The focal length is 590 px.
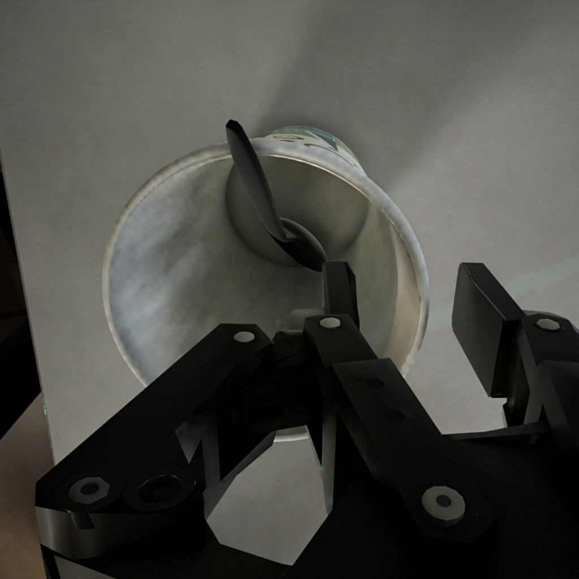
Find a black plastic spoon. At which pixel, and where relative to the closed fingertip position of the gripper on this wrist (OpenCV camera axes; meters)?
(260, 195), offset (-0.040, -0.026, -0.017)

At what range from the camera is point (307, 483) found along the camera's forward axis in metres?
0.327

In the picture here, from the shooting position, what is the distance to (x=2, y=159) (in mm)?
267

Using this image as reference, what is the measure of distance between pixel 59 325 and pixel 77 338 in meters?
0.011

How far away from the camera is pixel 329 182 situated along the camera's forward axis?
0.243 m

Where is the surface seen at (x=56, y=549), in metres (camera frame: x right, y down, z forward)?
(-0.032, 0.036, 0.080)

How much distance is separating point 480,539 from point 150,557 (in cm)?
4.4

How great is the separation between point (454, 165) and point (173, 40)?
0.412 feet

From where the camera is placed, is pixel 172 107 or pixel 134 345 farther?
pixel 172 107

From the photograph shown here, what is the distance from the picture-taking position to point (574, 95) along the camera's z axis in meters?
0.229

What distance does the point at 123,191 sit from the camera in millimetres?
267

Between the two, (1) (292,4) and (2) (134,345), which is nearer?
(2) (134,345)

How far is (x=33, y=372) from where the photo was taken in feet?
3.144

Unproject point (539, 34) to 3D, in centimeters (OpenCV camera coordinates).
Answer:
(9.4, -9.6, 22.2)

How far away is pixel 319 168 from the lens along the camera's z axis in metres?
0.241

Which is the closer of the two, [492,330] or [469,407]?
[492,330]

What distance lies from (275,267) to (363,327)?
7.3cm

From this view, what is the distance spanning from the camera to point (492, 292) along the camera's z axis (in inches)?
5.85
